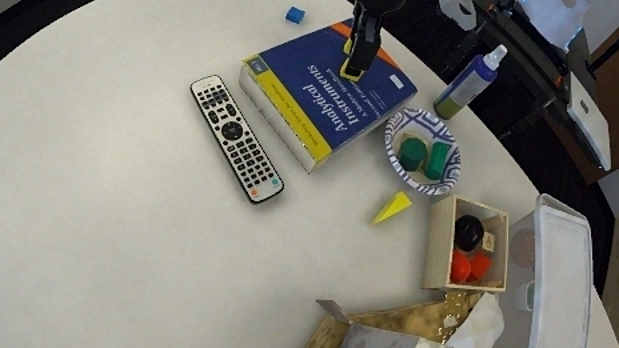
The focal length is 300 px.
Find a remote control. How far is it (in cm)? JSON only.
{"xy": [239, 144], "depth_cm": 40.0}
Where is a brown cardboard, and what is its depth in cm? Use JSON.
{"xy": [443, 323], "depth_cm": 29.3}
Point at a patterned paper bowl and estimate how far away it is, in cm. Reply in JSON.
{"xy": [434, 130], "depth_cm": 46.5}
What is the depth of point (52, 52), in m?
0.451
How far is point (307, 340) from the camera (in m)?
0.319
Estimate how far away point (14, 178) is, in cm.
34.3
